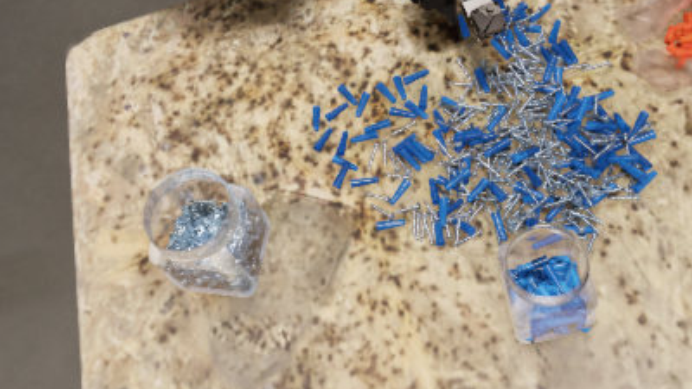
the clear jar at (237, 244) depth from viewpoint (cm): 77.7
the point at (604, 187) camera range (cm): 80.1
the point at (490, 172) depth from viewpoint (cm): 83.4
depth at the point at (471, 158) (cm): 85.0
